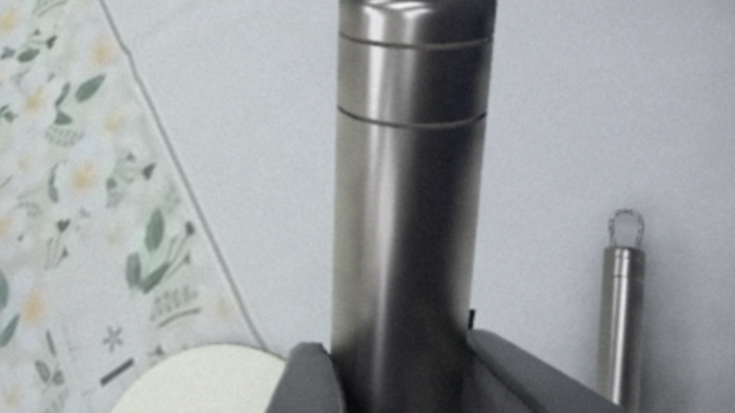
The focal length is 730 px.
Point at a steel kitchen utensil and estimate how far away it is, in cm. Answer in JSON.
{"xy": [406, 51], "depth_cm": 6.5}
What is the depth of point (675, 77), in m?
0.312
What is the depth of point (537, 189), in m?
0.319
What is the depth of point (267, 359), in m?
0.336
